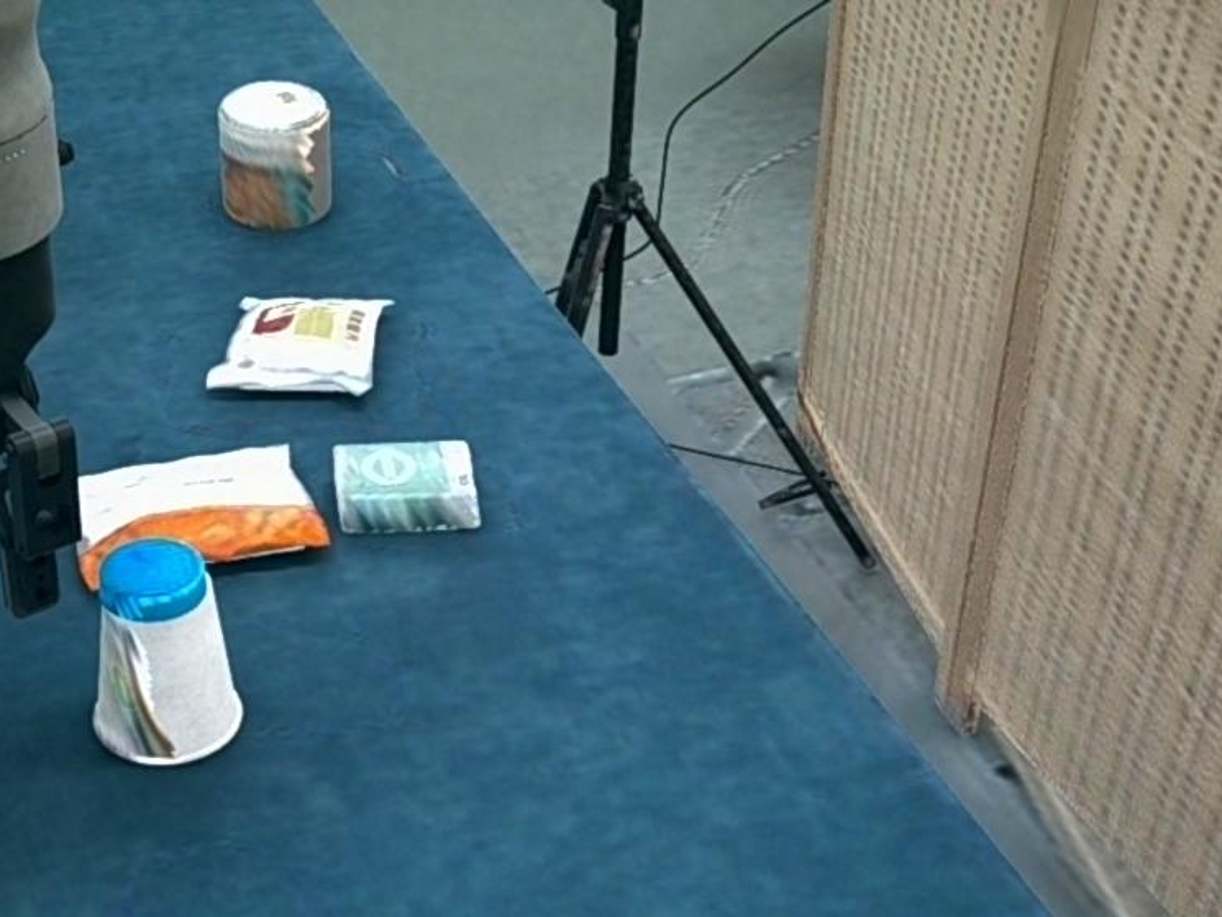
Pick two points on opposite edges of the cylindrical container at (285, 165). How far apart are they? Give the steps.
Physical size: about 7.1 cm
Edge pixels: (221, 165), (330, 165)
Size in the image = 330 - 221 = 109 px
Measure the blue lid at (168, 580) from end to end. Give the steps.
Physical size: about 4.9 cm
Edge pixels: (98, 580), (206, 580)
Size in the image = 206 - 98 = 108 px
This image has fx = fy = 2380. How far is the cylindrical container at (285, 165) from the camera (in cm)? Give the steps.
Depth = focal length * physical size / size in the image = 2380 * 7.1 / 109 = 155.0 cm
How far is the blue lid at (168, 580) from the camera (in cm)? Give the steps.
Depth = focal length * physical size / size in the image = 2380 * 4.9 / 108 = 108.0 cm
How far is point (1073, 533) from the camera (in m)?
2.088
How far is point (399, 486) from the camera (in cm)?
129.2
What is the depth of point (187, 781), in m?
1.135
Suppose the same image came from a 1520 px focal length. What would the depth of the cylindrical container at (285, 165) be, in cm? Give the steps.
Depth = focal length * physical size / size in the image = 1520 * 7.1 / 109 = 99.0 cm
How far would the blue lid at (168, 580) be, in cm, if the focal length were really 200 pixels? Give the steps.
Depth = focal length * physical size / size in the image = 200 * 4.9 / 108 = 9.1 cm
